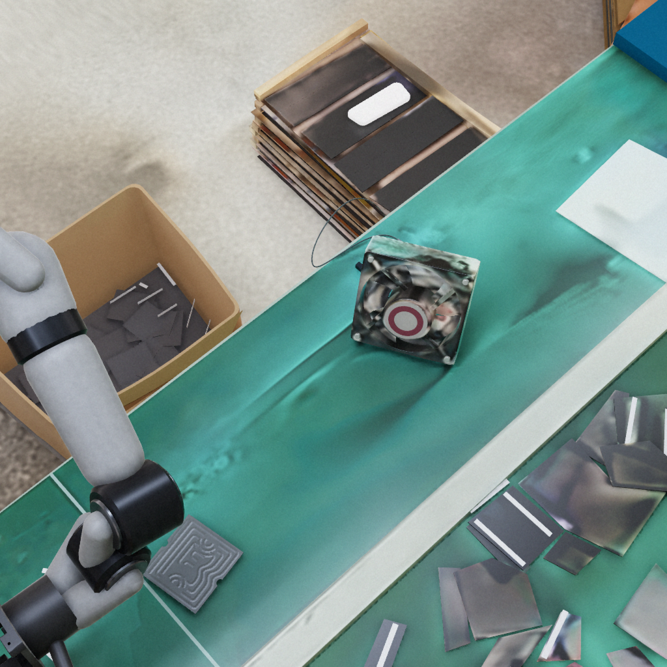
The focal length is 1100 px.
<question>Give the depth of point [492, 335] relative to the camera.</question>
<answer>~129.1 centimeters</answer>
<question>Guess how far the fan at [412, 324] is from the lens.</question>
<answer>~122.3 centimeters</answer>
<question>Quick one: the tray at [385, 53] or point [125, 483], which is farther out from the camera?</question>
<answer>the tray at [385, 53]</answer>
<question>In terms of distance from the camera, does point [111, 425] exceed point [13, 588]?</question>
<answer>nope</answer>
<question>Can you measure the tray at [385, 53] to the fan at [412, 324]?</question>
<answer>~121.3 centimeters</answer>
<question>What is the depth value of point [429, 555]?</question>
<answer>~116.2 centimeters</answer>
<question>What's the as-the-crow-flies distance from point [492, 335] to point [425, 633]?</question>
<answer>~36.1 centimeters</answer>
